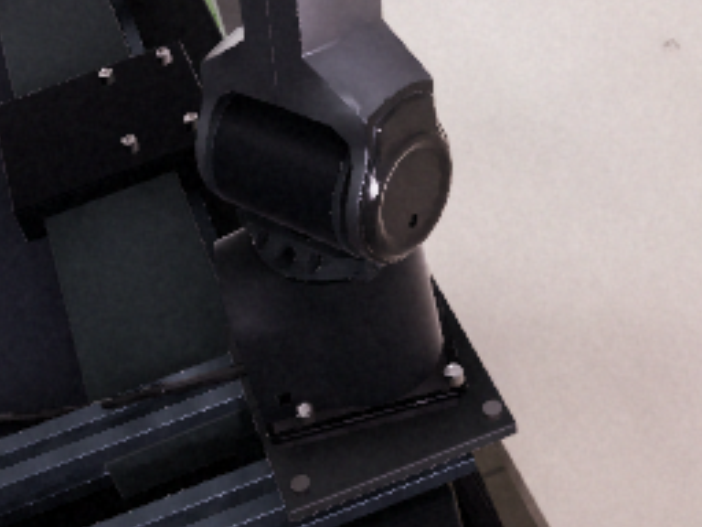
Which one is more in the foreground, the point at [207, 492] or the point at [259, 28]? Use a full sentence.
Between the point at [207, 492] and the point at [259, 28], the lens is nearest to the point at [259, 28].
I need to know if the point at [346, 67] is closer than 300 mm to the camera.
no
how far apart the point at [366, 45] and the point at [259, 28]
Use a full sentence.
The vector from the point at [366, 45] to the point at [259, 28] has a length of 42 mm.
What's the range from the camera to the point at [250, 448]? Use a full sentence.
Looking through the camera, the point at [250, 448] is about 651 mm away.
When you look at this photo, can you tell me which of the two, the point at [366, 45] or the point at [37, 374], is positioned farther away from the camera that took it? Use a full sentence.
Of the point at [366, 45] and the point at [37, 374], the more distant from the viewpoint is the point at [37, 374].
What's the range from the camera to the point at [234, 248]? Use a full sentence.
Relative to the camera, the point at [234, 248] sits at a depth of 560 mm.
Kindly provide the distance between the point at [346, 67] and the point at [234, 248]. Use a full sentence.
The point at [346, 67] and the point at [234, 248] are 118 mm apart.
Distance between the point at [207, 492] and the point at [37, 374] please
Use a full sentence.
The point at [37, 374] lies at a distance from the point at [207, 492] of about 156 mm.
